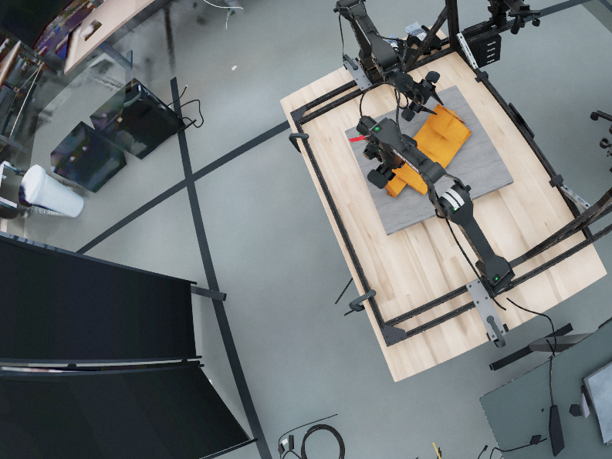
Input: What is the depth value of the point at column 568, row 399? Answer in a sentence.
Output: By my estimate, the point at column 568, row 399 is 74.4cm from the camera.
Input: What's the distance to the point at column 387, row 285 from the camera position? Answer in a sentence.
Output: From where the picture was taken, the point at column 387, row 285 is about 116.8cm away.
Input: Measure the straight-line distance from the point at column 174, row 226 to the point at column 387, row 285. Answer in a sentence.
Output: In the real scene, the point at column 174, row 226 and the point at column 387, row 285 are separated by 195.3cm, point to point.
